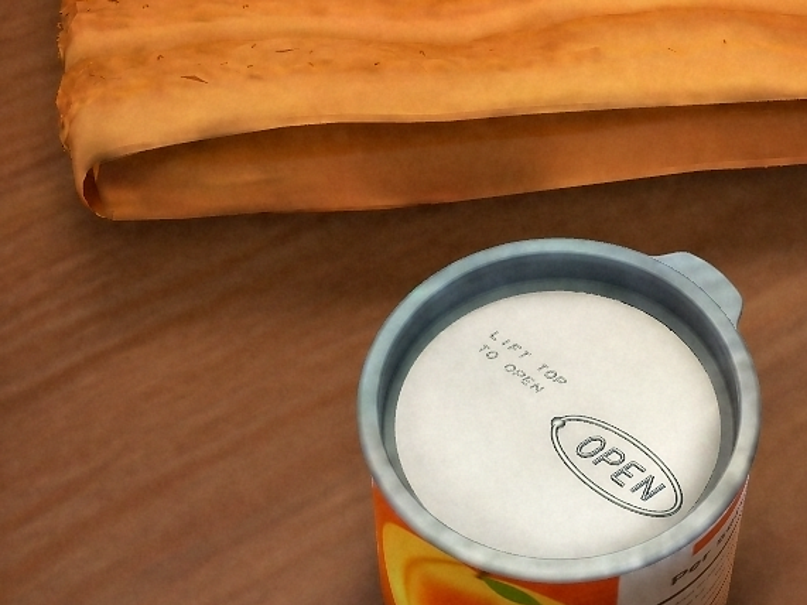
Query: Would the peach can near (546, 453) make it through a 10 centimeters-wide passage?
A) No
B) Yes
Result: B
Query: I want to know how far the peach can near (546, 453) is from the camera.
A) 22.9 centimeters
B) 14.0 centimeters
C) 37.7 centimeters
Result: C
